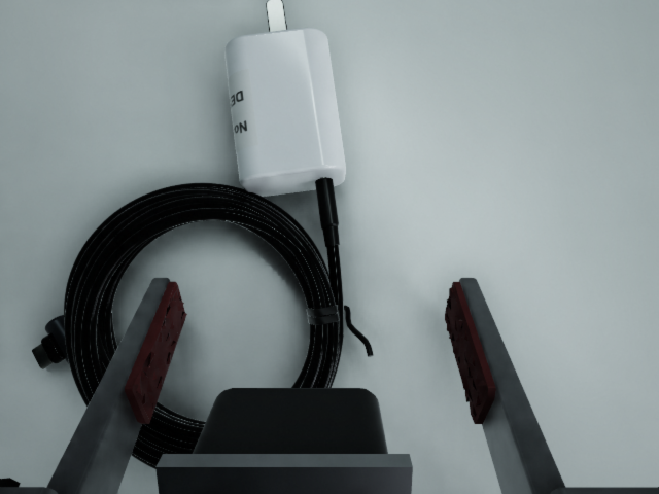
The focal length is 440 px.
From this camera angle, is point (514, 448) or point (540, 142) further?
point (540, 142)

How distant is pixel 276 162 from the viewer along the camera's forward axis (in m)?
0.141

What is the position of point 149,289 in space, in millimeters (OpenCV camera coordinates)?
(-55, 13, 135)

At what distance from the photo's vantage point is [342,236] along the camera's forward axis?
168mm

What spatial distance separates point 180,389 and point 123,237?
0.194 ft

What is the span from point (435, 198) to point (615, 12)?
10.8 cm

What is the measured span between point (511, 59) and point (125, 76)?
0.155 m

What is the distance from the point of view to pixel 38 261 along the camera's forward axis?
16.7 centimetres

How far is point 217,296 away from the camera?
0.166m

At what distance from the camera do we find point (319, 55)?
146 millimetres

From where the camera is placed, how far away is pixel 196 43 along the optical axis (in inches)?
6.97

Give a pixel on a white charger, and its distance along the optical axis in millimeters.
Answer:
(277, 144), 142 millimeters

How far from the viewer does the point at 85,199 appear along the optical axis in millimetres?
170

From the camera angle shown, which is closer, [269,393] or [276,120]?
[269,393]

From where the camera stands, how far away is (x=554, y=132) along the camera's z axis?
0.568 feet

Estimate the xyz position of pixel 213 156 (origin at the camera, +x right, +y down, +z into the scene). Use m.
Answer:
(-0.045, -0.035, 0.172)

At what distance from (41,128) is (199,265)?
0.084 meters

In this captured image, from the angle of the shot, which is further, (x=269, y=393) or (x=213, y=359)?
(x=213, y=359)
